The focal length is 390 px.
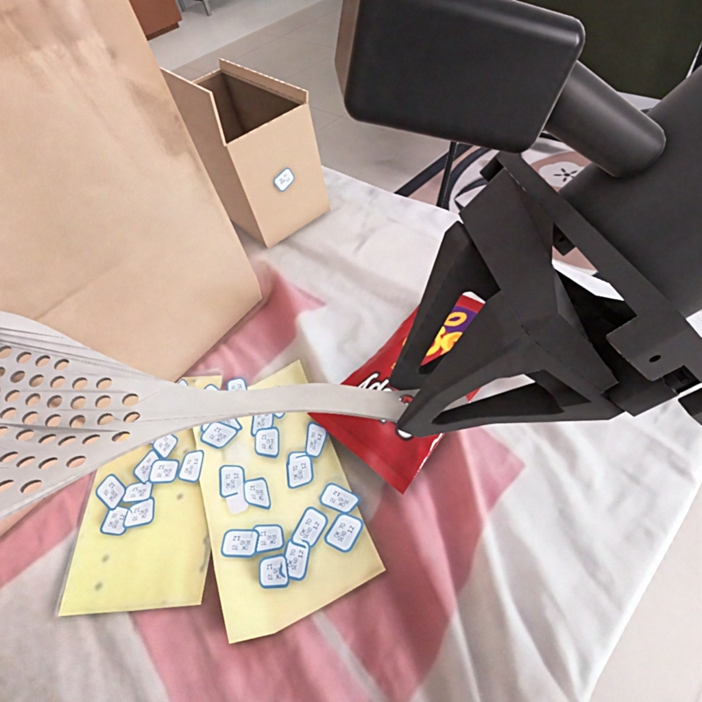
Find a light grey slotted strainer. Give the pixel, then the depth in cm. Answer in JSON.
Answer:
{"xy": [171, 402], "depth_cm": 17.5}

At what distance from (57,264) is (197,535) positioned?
231 millimetres

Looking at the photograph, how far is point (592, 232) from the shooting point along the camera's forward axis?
100 mm

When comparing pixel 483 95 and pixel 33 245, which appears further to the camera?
pixel 33 245

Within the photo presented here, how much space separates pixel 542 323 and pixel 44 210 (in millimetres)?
304

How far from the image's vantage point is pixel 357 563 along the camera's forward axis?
28.5 cm

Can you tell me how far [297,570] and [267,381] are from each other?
0.174 meters

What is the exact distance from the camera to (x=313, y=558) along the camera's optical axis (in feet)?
0.958

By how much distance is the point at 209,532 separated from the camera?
311 millimetres

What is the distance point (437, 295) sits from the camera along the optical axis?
0.151 m

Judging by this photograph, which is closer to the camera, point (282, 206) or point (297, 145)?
point (297, 145)

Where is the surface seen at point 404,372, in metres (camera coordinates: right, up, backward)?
(0.025, -0.010, -0.180)

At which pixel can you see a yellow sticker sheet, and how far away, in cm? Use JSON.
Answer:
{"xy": [266, 550], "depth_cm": 29.5}

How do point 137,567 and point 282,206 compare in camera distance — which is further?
point 282,206

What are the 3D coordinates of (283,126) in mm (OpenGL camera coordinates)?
(-76, 251, -433)

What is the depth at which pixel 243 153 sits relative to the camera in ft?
1.382

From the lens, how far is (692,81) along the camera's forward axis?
102mm

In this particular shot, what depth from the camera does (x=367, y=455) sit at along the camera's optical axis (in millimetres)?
313

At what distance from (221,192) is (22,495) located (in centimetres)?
46.7
